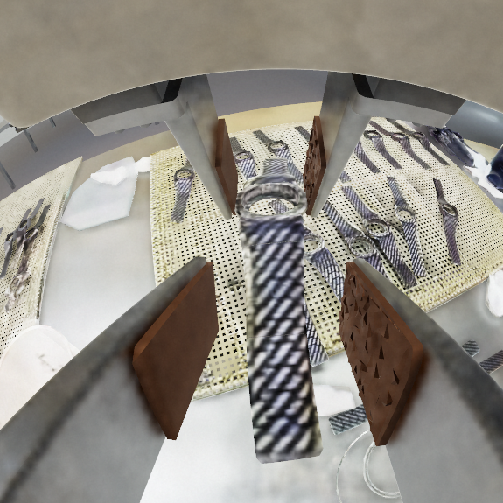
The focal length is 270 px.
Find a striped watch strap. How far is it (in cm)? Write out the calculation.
Pixel: (271, 270)
Opposite edges: (245, 312), (304, 308)
Span in pixels = sqrt((304 - 245)**2 + (312 - 308)**2) = 59 px
Actual span ~ 2.0 cm
Depth = focal length * actual span / span in pixels = 270 * 2.0 / 59 = 9.2 cm
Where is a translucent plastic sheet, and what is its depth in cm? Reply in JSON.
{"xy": [98, 207], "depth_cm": 41.4}
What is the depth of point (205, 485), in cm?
19.8
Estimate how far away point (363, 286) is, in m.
0.063
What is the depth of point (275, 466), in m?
0.210
